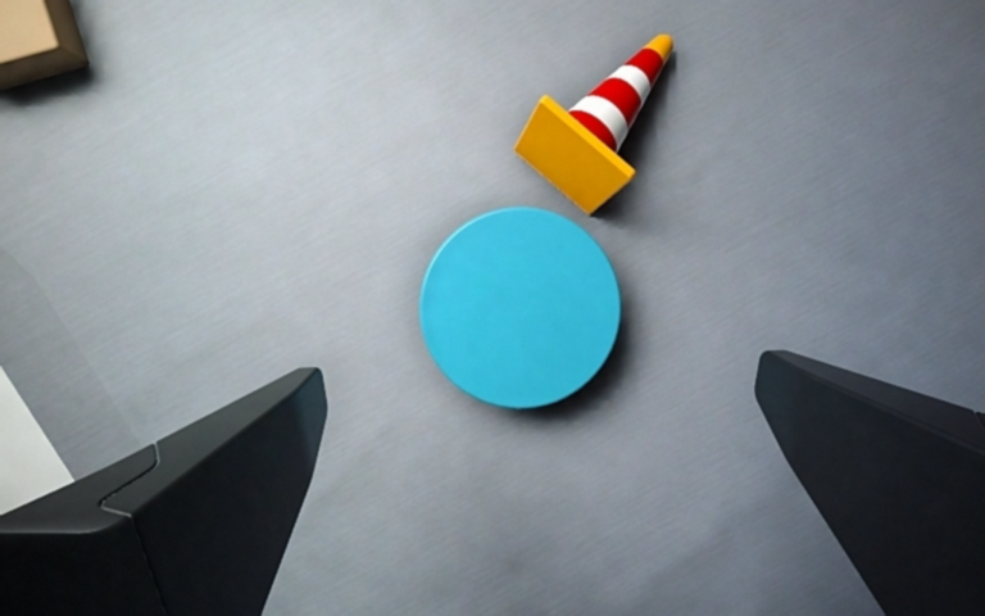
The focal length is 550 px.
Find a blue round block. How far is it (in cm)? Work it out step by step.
Pixel: (520, 282)
Endpoints: (520, 206), (520, 409)
Apparent span = 409 − 206 = 203 px
Physical span ≈ 5.1 cm
Distance from the camera = focal length × physical span ÷ apparent span = 550 × 5.1 ÷ 203 = 13.8 cm
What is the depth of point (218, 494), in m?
0.071
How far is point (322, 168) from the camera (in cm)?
15.0
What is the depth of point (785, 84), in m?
0.152
